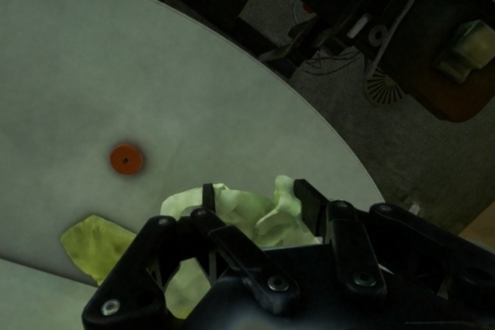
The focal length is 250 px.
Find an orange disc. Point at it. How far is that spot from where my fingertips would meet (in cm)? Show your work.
Where the fingertips would meet: at (252, 191), depth ≈ 17.2 cm
Orange disc: at (121, 163), depth ≈ 29.6 cm
Forward = object depth − fingertip depth = 29.6 − 17.2 = 12.4 cm
Right of the fingertips ≈ -13.6 cm
Down from the fingertips ≈ -2.9 cm
Straight-line distance = √(forward² + right² + down²) = √(12.4² + (-13.6)² + (-2.9)²) = 18.6 cm
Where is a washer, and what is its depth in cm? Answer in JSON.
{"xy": [375, 29], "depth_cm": 25.0}
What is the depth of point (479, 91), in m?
0.281
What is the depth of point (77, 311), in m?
0.324
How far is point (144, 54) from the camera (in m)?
0.266
